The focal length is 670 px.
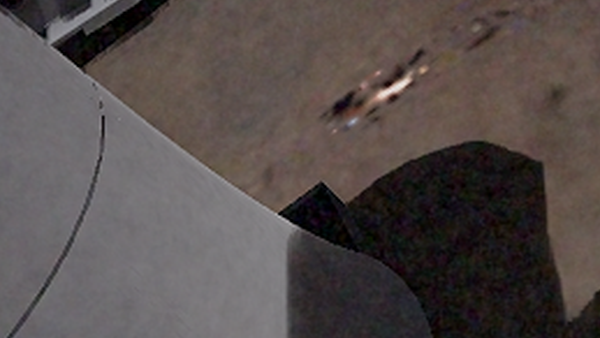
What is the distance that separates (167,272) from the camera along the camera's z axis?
0.161 m

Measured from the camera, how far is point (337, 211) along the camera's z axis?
0.986 feet

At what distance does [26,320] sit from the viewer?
5.45 inches

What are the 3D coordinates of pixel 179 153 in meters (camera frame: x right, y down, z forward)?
(-0.030, -0.003, 0.191)

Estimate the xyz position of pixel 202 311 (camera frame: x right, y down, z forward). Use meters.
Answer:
(-0.022, 0.035, 0.167)

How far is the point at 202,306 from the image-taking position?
0.548 ft

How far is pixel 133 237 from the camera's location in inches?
6.13

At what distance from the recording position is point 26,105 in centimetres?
14.5

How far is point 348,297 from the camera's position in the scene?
0.716 feet

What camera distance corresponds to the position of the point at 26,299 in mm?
138

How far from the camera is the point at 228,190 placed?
0.661 ft
